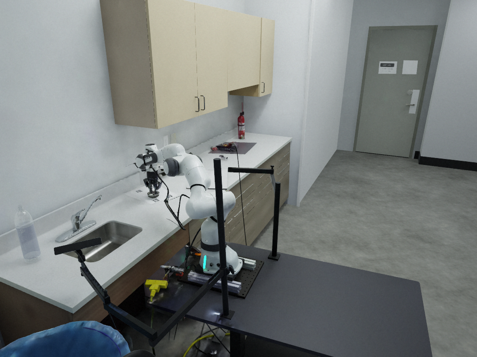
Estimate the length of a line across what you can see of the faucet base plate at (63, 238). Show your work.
Actual span ≈ 25.0 cm
Opposite edges: (56, 241), (94, 220)
Span in pixels = √((94 - 56)² + (241 - 220)²) = 43 px
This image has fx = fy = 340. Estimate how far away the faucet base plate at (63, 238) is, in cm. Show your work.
Depth = focal length × actual span / span in pixels = 340 × 25.0 / 43 = 197.7 cm
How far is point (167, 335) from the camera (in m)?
2.311
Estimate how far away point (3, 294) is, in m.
1.584
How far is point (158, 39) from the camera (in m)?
1.990
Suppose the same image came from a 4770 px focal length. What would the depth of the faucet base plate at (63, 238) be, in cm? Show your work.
Depth = focal length × actual span / span in pixels = 4770 × 25.0 / 43 = 2773.3 cm
